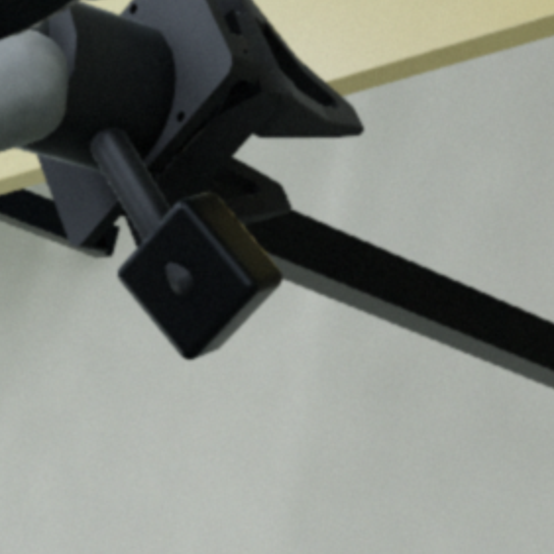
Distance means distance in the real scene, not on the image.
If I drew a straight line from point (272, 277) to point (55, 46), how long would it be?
About 4.3 inches.
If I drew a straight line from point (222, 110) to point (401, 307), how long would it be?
About 33.5 inches.
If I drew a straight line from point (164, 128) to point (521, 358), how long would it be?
About 37.7 inches.
